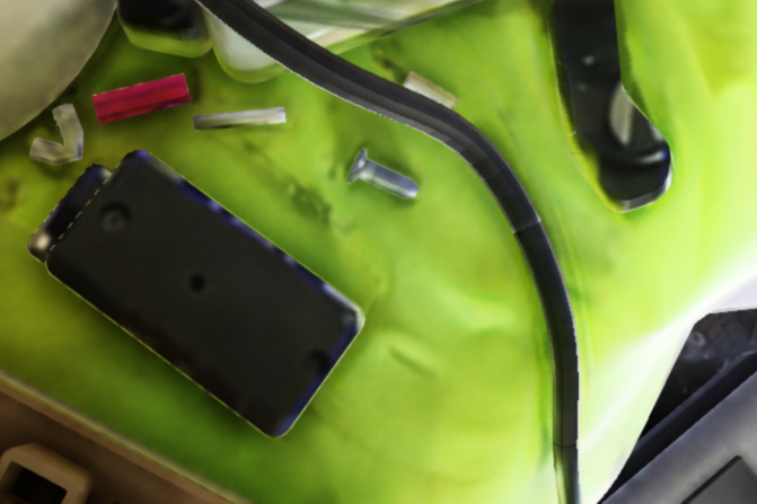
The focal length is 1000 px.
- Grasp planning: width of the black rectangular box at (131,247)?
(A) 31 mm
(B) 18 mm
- A
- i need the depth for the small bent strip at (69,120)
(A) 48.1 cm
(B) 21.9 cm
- B
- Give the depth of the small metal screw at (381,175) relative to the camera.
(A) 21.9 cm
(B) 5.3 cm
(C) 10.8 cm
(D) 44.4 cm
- A
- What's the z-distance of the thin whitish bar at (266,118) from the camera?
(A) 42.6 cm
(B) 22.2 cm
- B
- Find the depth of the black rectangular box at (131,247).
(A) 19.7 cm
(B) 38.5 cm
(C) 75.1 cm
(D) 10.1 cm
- A
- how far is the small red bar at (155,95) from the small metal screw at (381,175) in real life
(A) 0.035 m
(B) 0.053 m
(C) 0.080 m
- B
